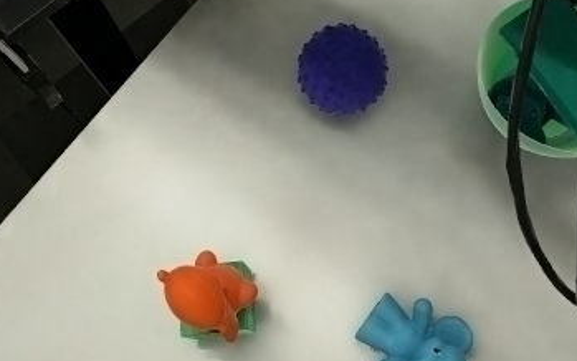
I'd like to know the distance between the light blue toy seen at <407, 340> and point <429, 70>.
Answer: 260 mm
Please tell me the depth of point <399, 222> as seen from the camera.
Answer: 559 mm
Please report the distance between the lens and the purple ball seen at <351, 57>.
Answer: 518 mm
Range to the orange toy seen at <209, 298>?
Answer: 424 mm
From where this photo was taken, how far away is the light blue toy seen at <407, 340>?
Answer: 504 mm
